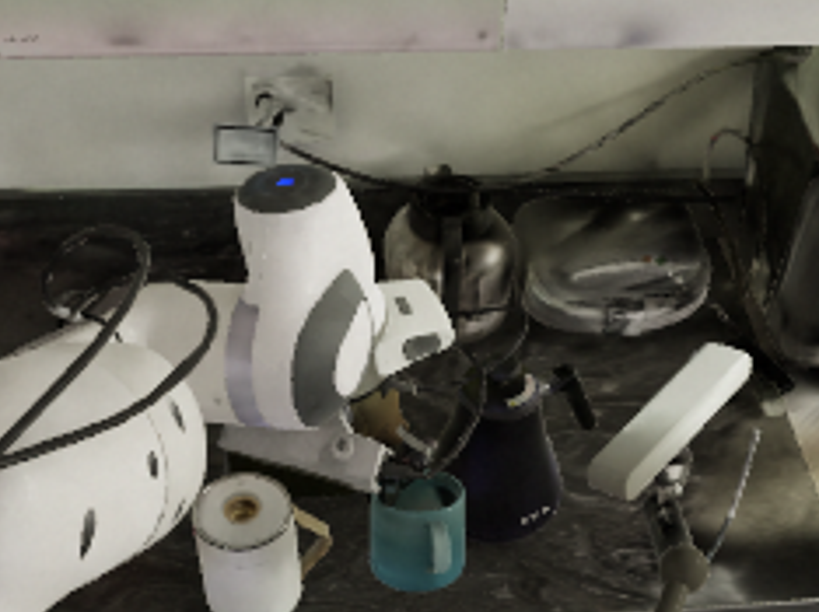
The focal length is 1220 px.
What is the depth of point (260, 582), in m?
1.141
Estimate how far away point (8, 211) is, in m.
1.497
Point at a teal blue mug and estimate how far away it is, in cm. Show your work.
Pixel: (421, 522)
Opposite edges: (371, 531), (465, 531)
Apparent span = 465 - 371 = 94 px
Physical span: about 8.2 cm
Depth = focal length * physical span / apparent span = 1220 * 8.2 / 94 = 106.4 cm
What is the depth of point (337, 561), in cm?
125.7
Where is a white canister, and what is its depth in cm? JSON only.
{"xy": [274, 571], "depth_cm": 114.2}
